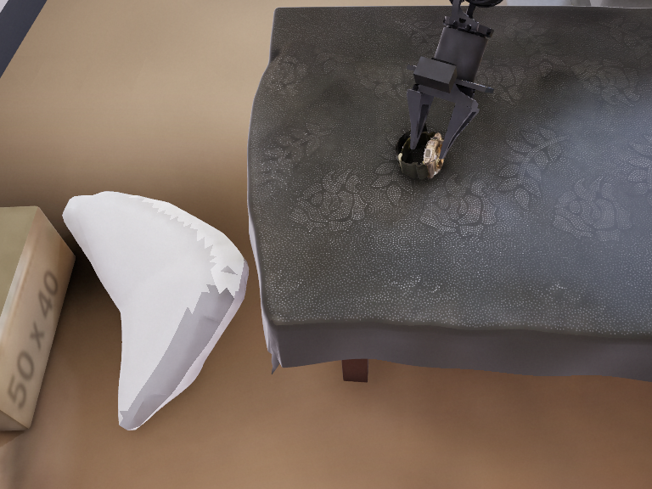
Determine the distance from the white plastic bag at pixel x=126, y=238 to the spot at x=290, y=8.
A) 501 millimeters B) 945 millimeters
A
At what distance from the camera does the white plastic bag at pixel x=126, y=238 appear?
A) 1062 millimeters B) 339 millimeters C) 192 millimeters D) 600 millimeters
A
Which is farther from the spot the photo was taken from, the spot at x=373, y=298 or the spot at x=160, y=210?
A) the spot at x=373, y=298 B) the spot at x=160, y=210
B
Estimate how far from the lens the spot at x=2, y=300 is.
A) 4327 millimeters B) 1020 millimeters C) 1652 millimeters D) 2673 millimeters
B
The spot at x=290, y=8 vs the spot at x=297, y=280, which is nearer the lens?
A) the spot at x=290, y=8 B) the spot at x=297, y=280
B
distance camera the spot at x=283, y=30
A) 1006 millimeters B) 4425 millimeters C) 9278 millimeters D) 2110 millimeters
A
